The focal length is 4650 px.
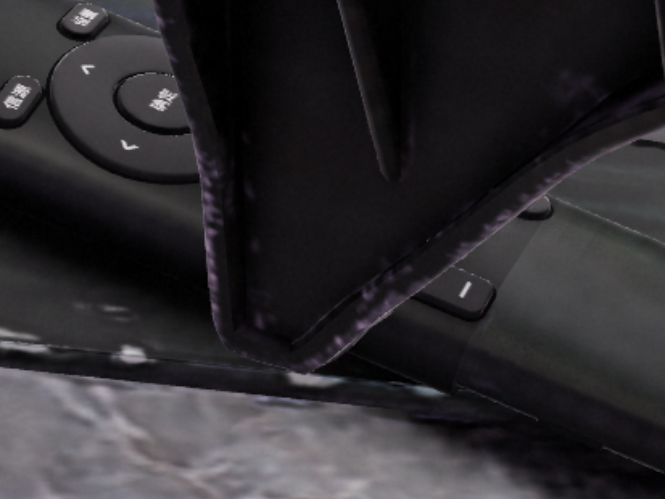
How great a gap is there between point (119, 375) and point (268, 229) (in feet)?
0.245

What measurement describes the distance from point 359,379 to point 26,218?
0.050 metres

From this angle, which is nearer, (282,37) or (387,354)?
(282,37)

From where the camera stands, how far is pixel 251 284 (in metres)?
0.535

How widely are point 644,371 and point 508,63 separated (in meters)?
0.103

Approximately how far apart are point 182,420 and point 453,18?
0.107 meters

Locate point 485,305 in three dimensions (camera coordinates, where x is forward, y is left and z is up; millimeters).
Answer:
(598, -20, -7)

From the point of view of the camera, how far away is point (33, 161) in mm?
606

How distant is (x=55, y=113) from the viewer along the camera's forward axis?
610mm

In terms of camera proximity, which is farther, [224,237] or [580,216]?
[580,216]

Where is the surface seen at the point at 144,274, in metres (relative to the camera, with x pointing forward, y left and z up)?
(0.610, 0.025, -0.003)

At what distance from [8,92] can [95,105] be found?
12 mm

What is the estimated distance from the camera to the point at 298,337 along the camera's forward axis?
1.757 feet

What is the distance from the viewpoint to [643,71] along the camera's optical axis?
0.493m

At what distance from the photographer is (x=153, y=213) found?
0.602 metres

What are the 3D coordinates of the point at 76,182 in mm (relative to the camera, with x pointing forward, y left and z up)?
(604, 33, 9)

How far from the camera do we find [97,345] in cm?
59.7

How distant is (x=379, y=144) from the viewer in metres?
0.512

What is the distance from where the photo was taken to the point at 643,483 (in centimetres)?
60.0

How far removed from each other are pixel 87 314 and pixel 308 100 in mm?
93
